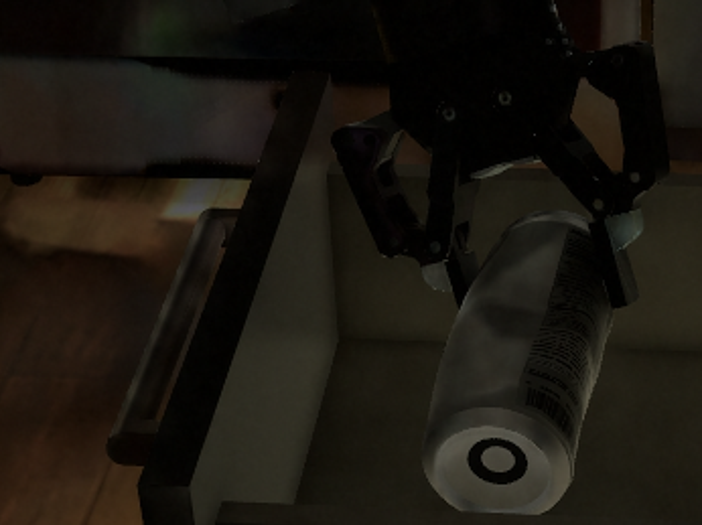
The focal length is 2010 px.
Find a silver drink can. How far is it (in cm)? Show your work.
Position in the image: (508, 371)
Endpoints: (446, 343), (596, 382)
Size in pixels = √((596 - 446)² + (382 - 343)²) = 155 px
Real size ≈ 6.1 cm
Distance = focal length × real size / size in pixels = 2010 × 6.1 / 155 = 79.1 cm
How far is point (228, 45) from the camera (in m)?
2.083
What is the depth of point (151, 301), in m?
2.099
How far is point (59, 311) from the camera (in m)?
2.083
